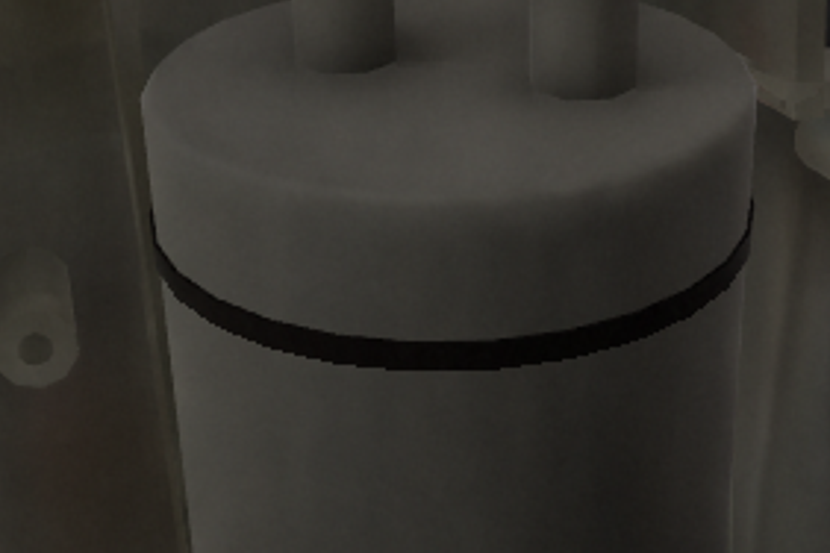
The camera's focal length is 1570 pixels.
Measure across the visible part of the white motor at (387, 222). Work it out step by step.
Real span ≈ 2.5 cm
Endpoints: (153, 251), (750, 178)
Span in the image = sqrt((750 - 153)^2 + (251 - 178)^2) = 601 px
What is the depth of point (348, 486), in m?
0.06
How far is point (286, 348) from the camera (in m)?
0.06
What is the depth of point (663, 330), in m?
0.06
